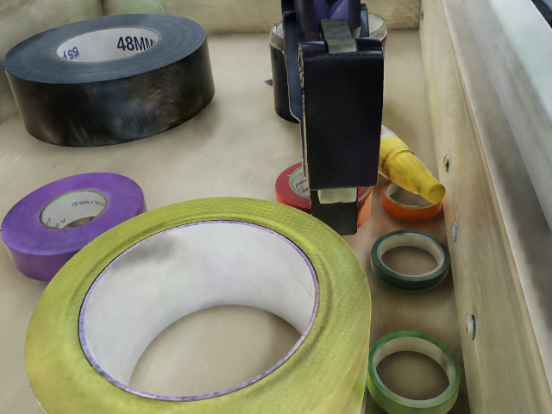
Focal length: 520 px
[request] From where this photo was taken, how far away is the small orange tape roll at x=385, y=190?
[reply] About 28.4 cm
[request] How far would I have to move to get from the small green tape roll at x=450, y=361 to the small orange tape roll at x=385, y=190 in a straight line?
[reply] About 11.4 cm
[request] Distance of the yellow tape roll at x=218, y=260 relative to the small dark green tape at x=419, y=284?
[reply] About 8.9 cm
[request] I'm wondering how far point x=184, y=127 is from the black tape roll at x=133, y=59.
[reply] About 5.8 cm
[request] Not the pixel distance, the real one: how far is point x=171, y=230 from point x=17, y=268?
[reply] About 11.1 cm
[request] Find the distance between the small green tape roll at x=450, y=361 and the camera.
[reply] About 19.2 cm
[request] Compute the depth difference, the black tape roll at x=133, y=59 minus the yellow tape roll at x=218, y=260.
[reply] About 14.9 cm
